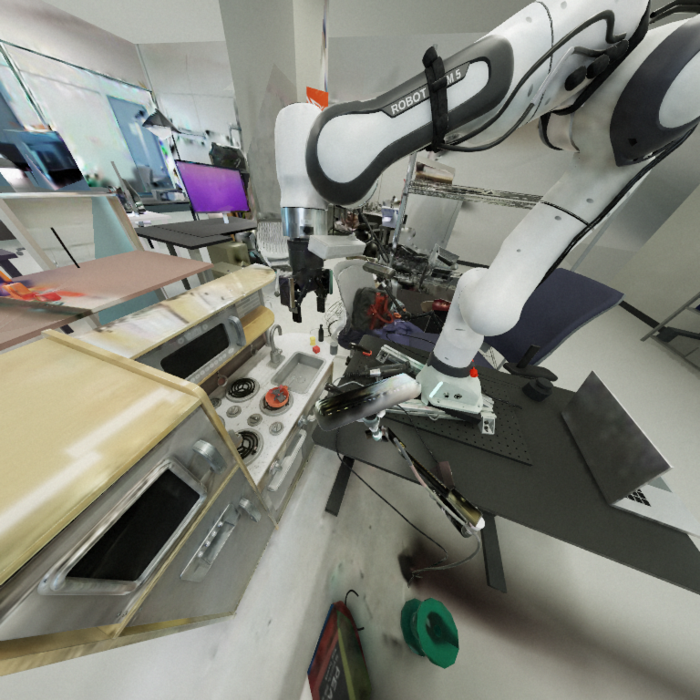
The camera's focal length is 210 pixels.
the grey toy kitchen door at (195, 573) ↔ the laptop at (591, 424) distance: 44.9 inches
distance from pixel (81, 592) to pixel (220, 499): 9.2 inches
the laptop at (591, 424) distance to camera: 25.1 inches
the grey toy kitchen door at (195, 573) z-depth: 18.2 inches
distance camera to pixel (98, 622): 11.2 inches
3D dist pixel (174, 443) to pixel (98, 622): 9.6 inches
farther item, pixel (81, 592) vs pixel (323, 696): Pixel (323, 696)
